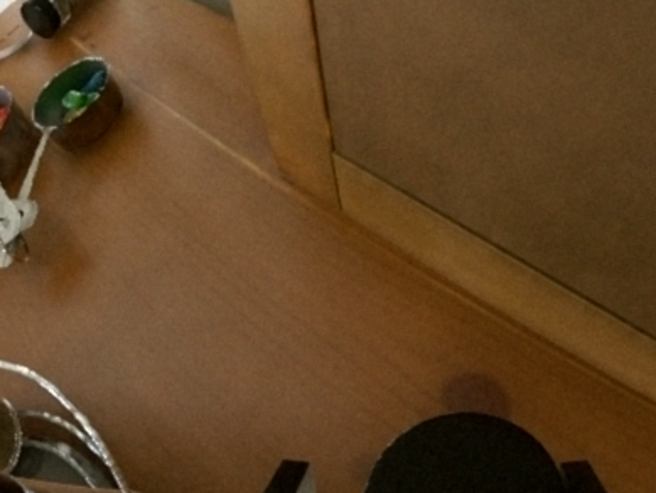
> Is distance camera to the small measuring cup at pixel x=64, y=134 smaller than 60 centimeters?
Yes.
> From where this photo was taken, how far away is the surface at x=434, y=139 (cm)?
14.8 centimeters.
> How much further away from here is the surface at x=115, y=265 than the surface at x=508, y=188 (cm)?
10.7 centimeters.
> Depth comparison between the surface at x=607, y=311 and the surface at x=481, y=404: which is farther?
The surface at x=481, y=404.
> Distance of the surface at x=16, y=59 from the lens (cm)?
36.9 centimeters.
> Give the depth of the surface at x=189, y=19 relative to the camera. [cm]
33.7 centimeters.
